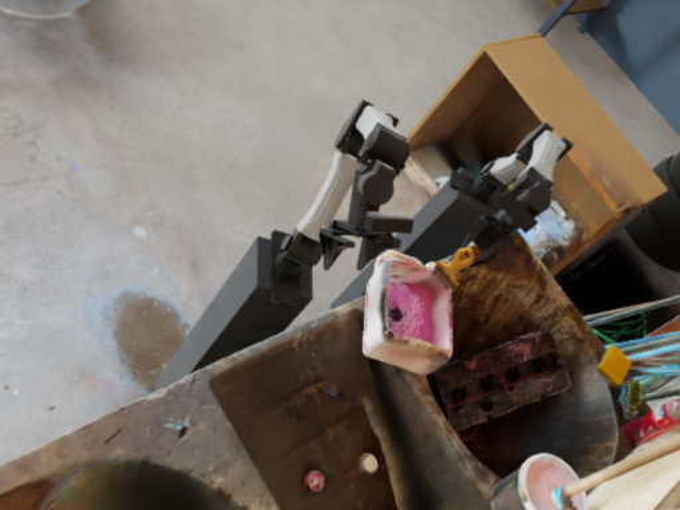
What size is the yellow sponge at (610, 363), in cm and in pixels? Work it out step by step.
Physical span ≈ 7.9 cm
Opposite edges: (603, 356), (625, 376)
Apparent span = √((625 − 603)² + (376 − 356)²) = 30 px
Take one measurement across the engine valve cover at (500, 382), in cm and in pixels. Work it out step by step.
Physical span ≈ 18.1 cm
Opposite edges: (485, 348), (512, 410)
Apparent span = √((512 − 485)² + (410 − 348)²) = 68 px
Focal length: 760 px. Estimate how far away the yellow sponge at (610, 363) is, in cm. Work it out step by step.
Distance from the camera = focal length × physical span ÷ apparent span = 760 × 7.9 ÷ 30 = 200.1 cm
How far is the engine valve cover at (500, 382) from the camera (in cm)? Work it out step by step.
Distance from the camera = focal length × physical span ÷ apparent span = 760 × 18.1 ÷ 68 = 202.3 cm
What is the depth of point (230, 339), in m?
1.902
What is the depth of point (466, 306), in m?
2.165
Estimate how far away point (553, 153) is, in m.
1.801
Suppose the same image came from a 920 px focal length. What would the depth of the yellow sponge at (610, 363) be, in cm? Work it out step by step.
Distance from the camera = focal length × physical span ÷ apparent span = 920 × 7.9 ÷ 30 = 242.3 cm
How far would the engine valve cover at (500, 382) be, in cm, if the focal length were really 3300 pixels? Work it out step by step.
Distance from the camera = focal length × physical span ÷ apparent span = 3300 × 18.1 ÷ 68 = 878.4 cm
